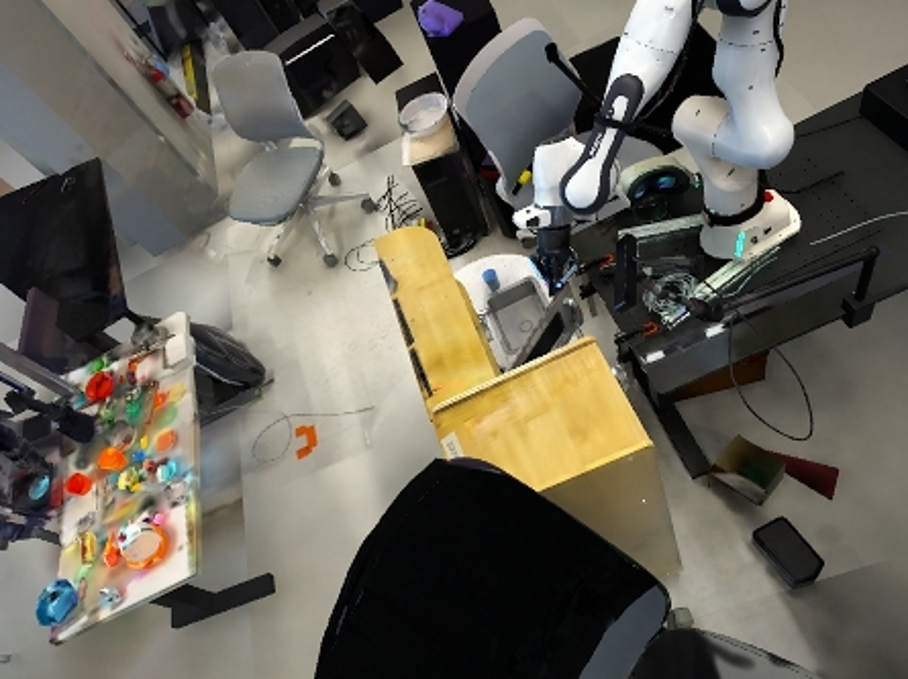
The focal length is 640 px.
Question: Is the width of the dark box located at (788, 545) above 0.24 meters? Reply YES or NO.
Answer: NO.

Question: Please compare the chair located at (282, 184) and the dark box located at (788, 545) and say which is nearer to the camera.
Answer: Closer: the dark box

